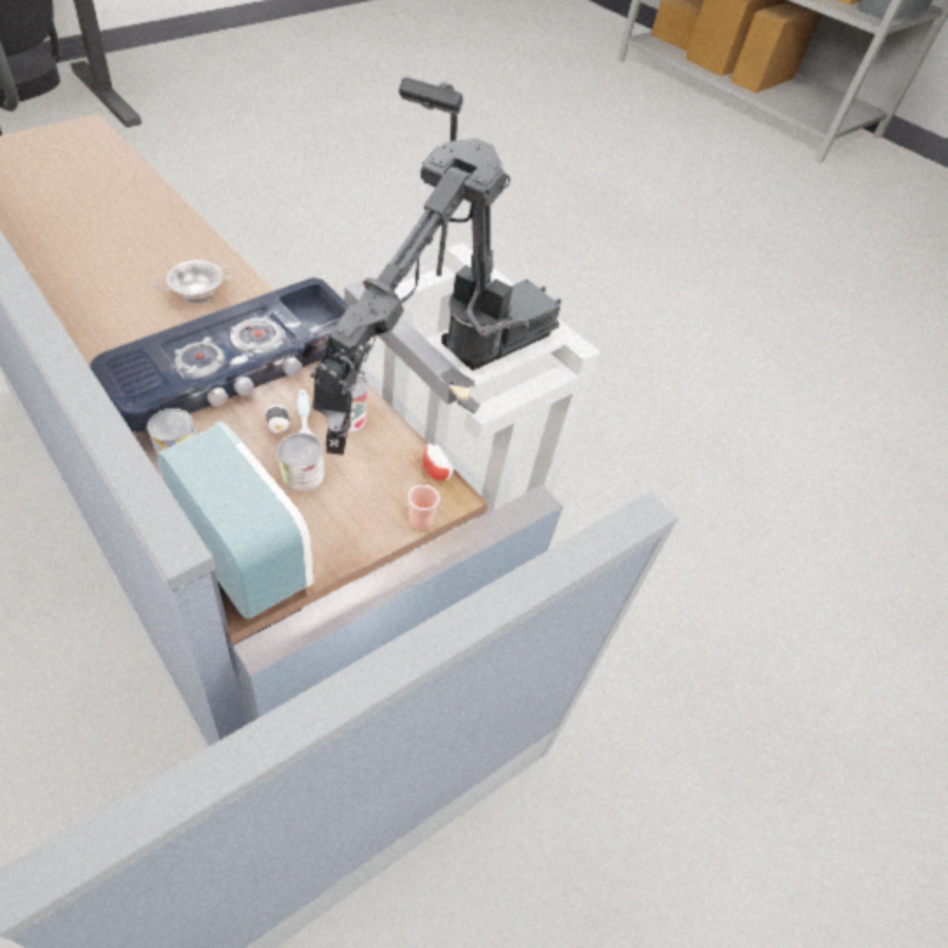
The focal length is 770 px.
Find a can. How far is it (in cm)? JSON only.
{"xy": [311, 468], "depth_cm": 108.4}
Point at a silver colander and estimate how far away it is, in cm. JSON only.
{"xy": [201, 290], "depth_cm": 139.3}
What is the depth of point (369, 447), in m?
1.173
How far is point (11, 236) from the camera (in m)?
1.486
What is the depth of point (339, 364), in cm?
96.1
